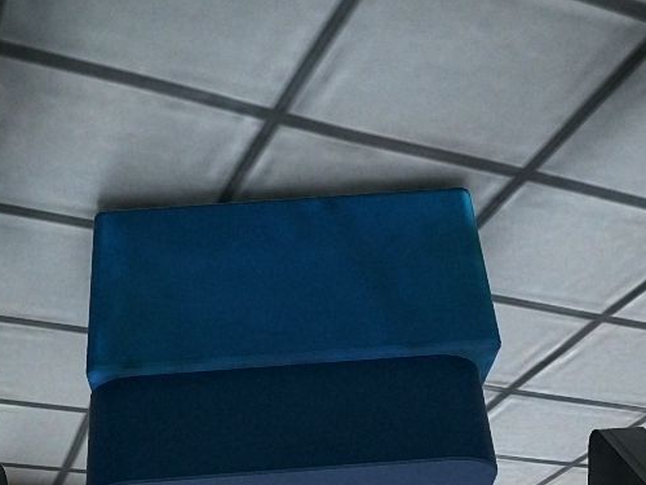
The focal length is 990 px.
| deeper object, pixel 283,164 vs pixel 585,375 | pixel 585,375 |
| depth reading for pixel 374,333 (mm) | 158 |
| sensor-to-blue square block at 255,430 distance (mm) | 150 |
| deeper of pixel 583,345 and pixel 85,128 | pixel 583,345 |
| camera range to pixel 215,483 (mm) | 148 |
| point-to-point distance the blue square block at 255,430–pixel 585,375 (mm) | 123 |
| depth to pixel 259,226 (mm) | 169 |
